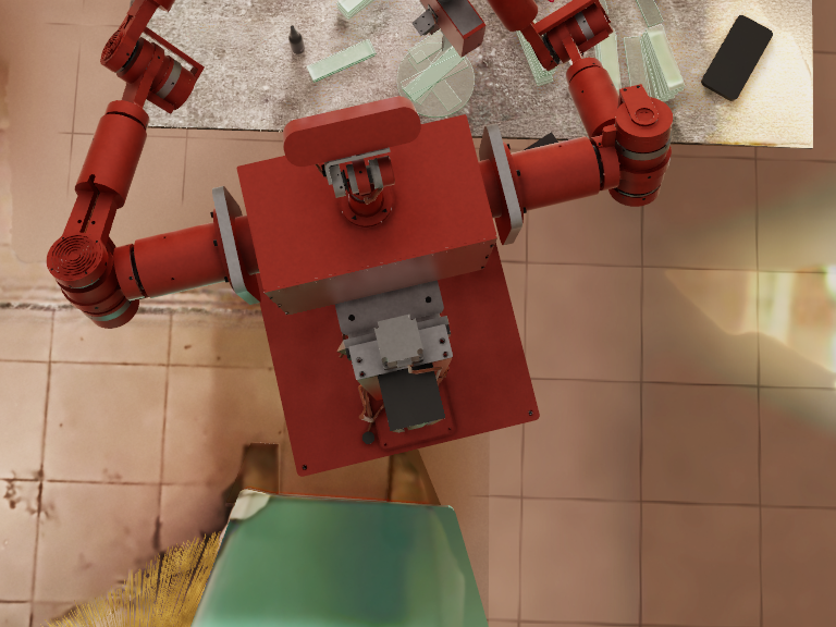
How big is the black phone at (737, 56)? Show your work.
Physical span ~ 15.5 cm
Edge pixels: (716, 93), (757, 22)
Span in the image = sqrt((757 - 716)**2 + (93 - 22)**2) = 82 px
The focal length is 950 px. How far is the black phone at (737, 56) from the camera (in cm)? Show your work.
Distance from the camera = focal length * physical span / span in the image = 950 * 15.5 / 82 = 179.6 cm
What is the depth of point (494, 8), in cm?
144.6
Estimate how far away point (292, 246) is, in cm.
119.5
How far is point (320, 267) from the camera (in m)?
1.192
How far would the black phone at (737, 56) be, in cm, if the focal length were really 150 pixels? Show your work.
Distance from the camera = focal length * physical span / span in the image = 150 * 15.5 / 82 = 28.4 cm
